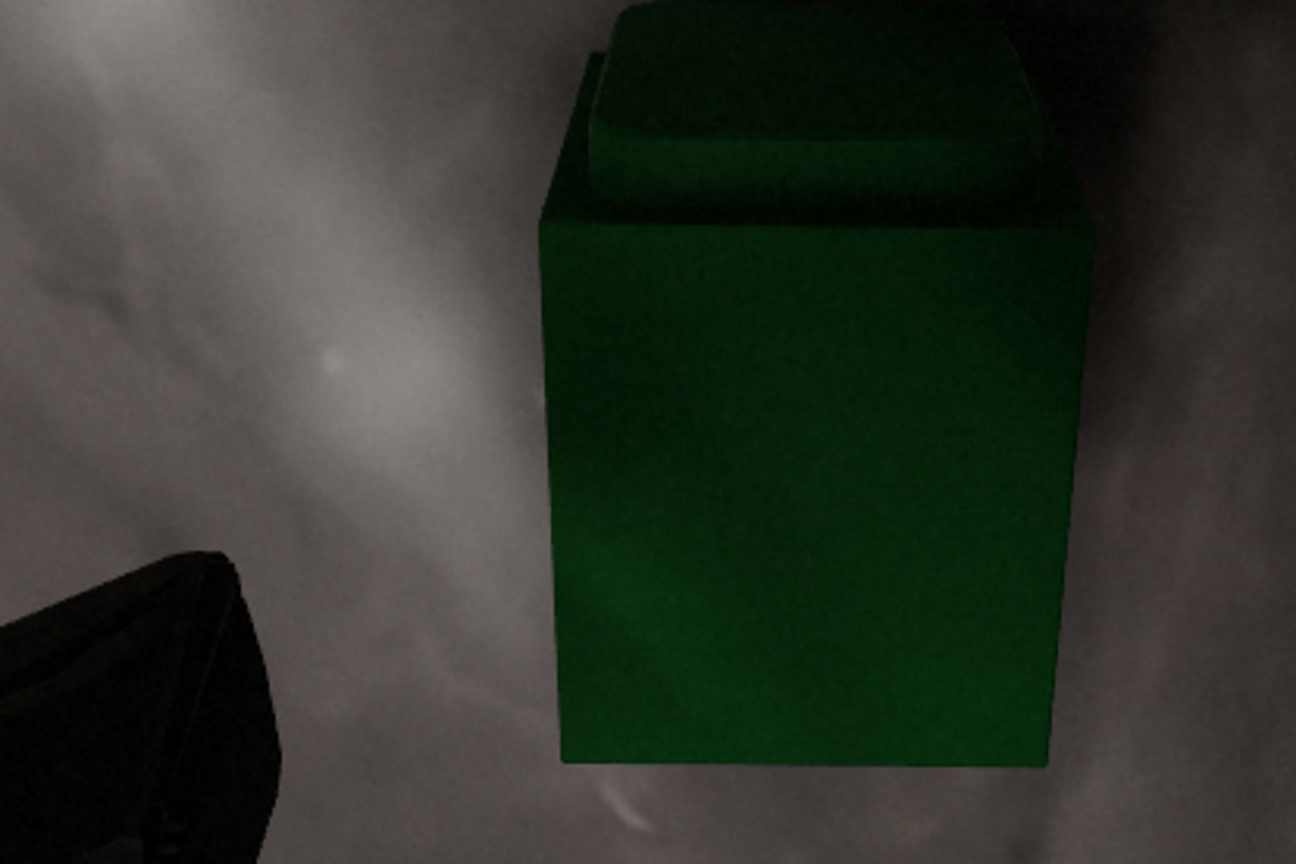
[INFO] width of the green toy brick at pixel (828,489) in scene: 0.032 m
[INFO] the green toy brick at pixel (828,489) longest visible dimension: 0.050 m
